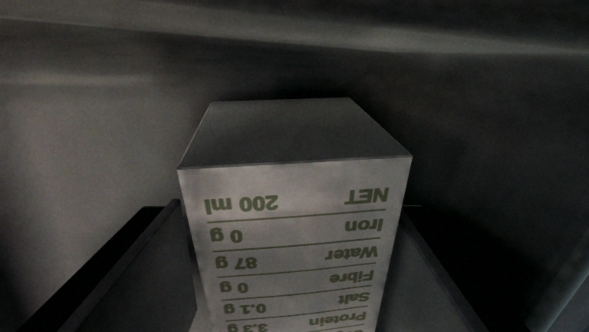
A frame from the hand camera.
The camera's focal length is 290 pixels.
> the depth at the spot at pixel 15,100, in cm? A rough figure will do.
Roughly 6 cm.
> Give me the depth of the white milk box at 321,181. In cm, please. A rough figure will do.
Roughly 5 cm.
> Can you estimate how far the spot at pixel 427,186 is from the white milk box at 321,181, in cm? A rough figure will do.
Roughly 4 cm.
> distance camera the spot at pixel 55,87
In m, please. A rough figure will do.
Roughly 0.06 m.
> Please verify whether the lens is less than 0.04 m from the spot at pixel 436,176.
No.
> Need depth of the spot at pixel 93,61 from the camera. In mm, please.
Roughly 61 mm.
